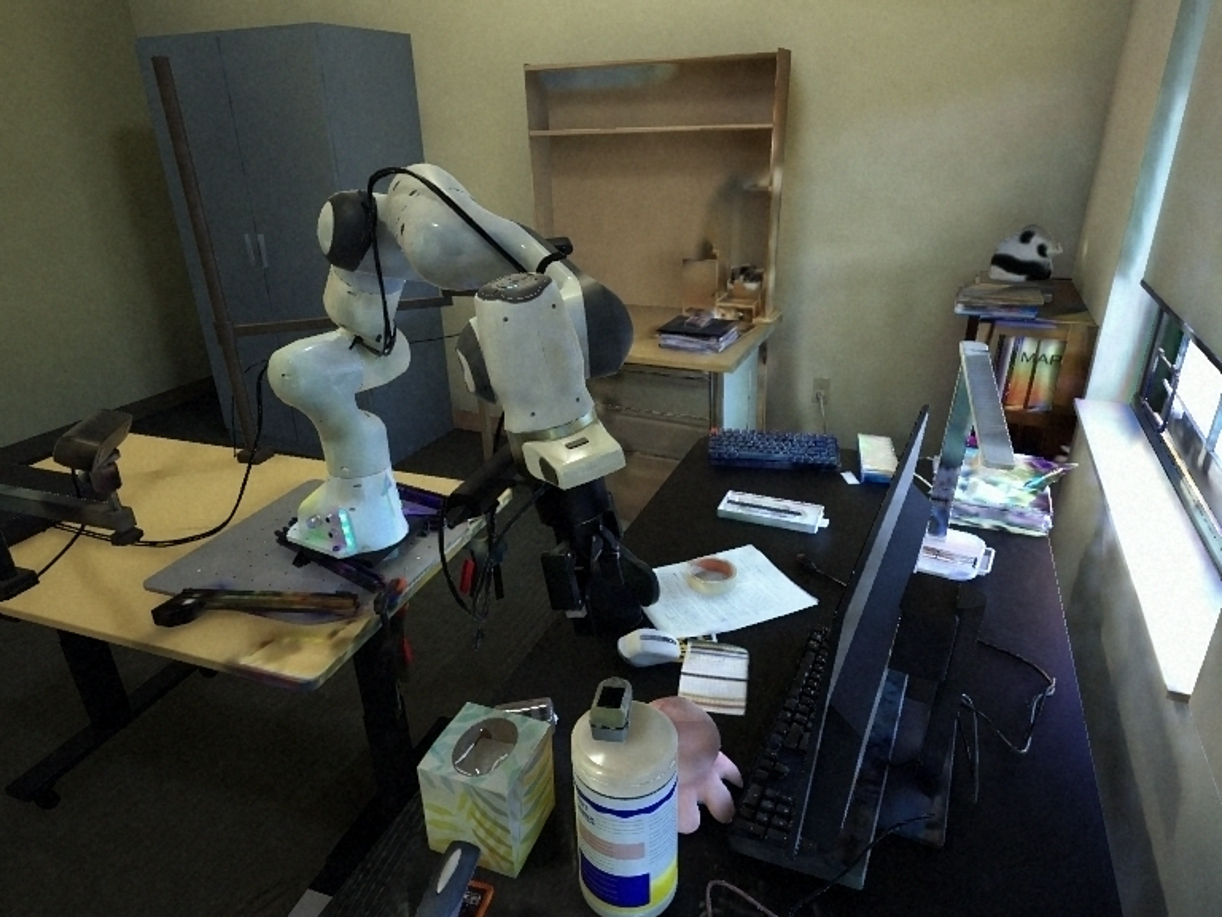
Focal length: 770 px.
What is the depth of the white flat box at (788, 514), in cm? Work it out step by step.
Real span ≈ 22.6 cm
Edge pixels: (720, 503), (828, 521)
Span in pixels = √((828 - 720)² + (521 - 503)²) = 109 px
Distance from the camera = focal length × real span / span in pixels = 770 × 22.6 / 109 = 159.7 cm
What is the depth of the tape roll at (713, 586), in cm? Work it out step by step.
Real span ≈ 8.7 cm
Edge pixels: (687, 576), (736, 576)
Span in pixels = 736 - 687 = 49 px
Distance from the camera = focal length × real span / span in pixels = 770 × 8.7 / 49 = 136.7 cm
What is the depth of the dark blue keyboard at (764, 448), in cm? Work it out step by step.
Real span ≈ 31.7 cm
Edge pixels: (708, 445), (839, 453)
Span in pixels = √((839 - 708)² + (453 - 445)²) = 131 px
Distance from the camera = focal length × real span / span in pixels = 770 × 31.7 / 131 = 186.3 cm
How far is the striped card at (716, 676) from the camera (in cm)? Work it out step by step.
Real span ≈ 9.9 cm
Edge pixels: (681, 672), (747, 681)
Span in pixels = √((747 - 681)² + (681 - 672)²) = 67 px
Distance from the camera = focal length × real span / span in pixels = 770 × 9.9 / 67 = 113.8 cm
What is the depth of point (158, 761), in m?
2.003
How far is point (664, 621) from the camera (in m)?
1.297
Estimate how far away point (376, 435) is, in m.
1.348
